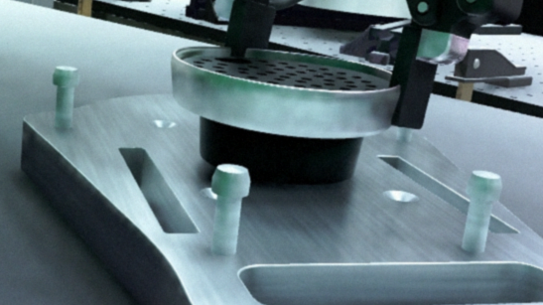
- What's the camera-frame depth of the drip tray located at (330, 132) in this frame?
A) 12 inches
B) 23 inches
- A
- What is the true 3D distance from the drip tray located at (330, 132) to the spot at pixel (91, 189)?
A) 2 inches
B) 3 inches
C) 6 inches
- B
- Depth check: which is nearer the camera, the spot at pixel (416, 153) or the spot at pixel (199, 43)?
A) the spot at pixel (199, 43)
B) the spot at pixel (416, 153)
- B
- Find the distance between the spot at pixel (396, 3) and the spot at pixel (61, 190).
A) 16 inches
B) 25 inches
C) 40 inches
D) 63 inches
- B
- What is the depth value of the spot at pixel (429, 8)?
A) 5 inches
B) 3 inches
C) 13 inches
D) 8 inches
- C
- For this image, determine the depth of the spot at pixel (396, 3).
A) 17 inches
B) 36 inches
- B
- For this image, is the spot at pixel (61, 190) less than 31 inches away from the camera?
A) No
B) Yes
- B
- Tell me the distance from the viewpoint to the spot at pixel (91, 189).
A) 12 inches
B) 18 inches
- A
